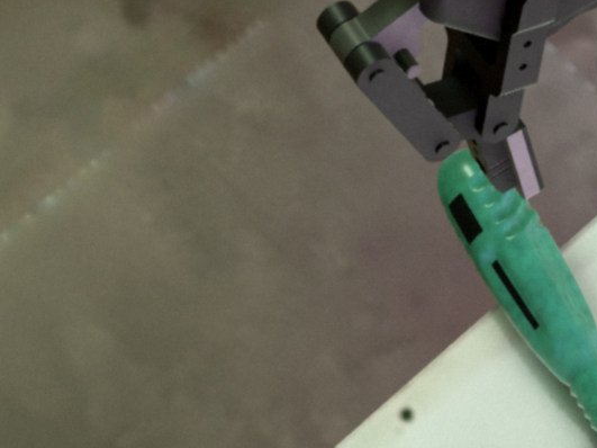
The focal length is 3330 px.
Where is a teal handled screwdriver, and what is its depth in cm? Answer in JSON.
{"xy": [561, 314], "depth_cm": 108.5}
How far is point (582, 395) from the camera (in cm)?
108.0
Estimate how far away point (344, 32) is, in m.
0.909
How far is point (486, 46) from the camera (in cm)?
94.0
